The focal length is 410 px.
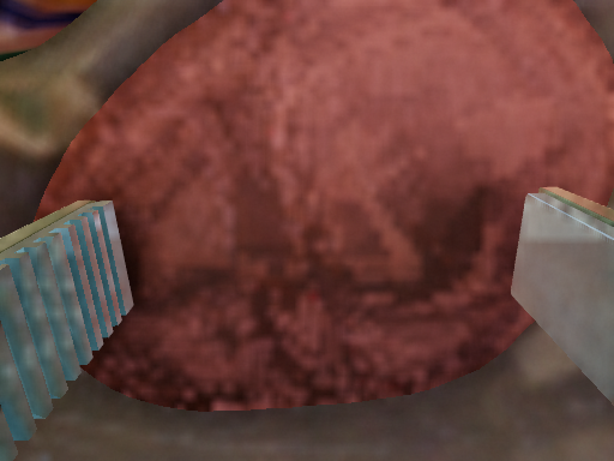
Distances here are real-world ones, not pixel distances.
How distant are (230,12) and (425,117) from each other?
0.157ft

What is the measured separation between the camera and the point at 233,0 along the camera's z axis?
8.9cm

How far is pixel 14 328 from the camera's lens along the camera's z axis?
55mm

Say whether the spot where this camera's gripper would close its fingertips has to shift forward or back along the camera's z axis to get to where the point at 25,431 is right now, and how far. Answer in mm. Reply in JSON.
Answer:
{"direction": "back", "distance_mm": 29}

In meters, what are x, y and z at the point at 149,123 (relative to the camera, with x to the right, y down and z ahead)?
(-0.036, -0.025, 0.094)

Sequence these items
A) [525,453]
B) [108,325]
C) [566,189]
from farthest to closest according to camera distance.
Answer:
[525,453], [566,189], [108,325]

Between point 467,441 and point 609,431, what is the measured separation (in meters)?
0.051

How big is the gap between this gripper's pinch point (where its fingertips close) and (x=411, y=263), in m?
0.028

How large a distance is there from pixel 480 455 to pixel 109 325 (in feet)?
0.471

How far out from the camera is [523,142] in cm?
9.5

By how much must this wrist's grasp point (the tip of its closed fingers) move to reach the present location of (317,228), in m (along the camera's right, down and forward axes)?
(0.000, -0.005, 0.005)

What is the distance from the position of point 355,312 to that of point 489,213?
1.60 inches

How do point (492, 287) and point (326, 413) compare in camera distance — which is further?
point (326, 413)

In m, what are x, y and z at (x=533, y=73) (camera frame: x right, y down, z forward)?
(0.050, -0.035, 0.091)

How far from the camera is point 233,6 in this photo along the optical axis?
88mm

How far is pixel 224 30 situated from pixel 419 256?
2.66 inches

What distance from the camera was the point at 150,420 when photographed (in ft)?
0.488

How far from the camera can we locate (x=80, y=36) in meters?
0.111

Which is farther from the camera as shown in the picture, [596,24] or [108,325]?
[596,24]

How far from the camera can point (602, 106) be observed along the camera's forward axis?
97mm

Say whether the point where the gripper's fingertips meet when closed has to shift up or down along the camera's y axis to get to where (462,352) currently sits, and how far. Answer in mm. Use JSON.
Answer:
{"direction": "down", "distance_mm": 30}

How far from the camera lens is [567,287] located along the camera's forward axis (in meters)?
0.068

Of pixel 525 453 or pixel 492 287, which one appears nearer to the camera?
pixel 492 287

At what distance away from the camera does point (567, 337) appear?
6.8cm

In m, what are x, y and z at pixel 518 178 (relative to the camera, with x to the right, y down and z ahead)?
(0.050, -0.012, 0.097)

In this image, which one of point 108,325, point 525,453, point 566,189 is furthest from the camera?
point 525,453

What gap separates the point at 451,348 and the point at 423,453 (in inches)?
2.66
